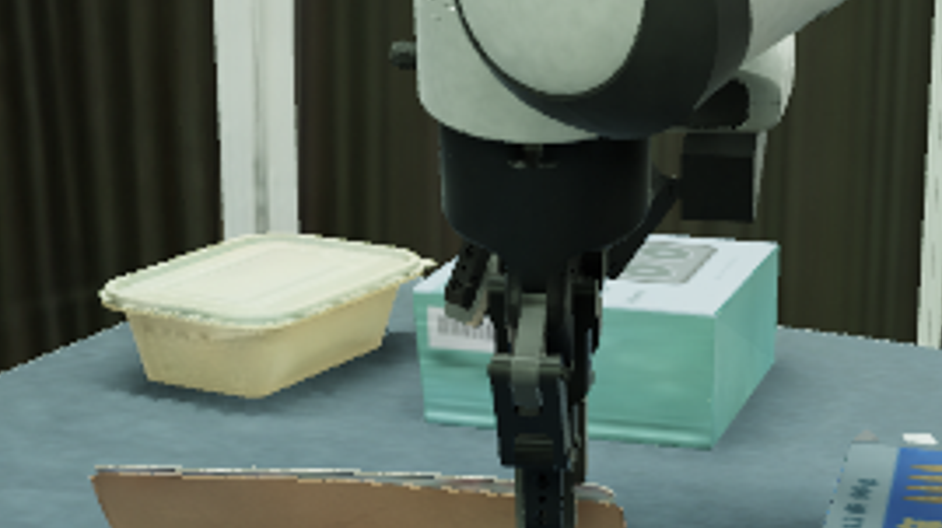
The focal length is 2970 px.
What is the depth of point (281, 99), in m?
2.18
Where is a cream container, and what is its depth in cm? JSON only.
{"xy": [355, 330], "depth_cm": 170.7}
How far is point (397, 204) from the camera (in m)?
2.23
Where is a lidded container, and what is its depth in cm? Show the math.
Pixel: (218, 284)
Edge pixels: (109, 279), (398, 279)
Apparent size = 398 - 109 = 289 px
Physical size ~ 16.3 cm
Depth = focal length * physical size / apparent size = 2970 * 16.3 / 289 = 167.5 cm
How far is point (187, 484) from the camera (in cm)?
113.7
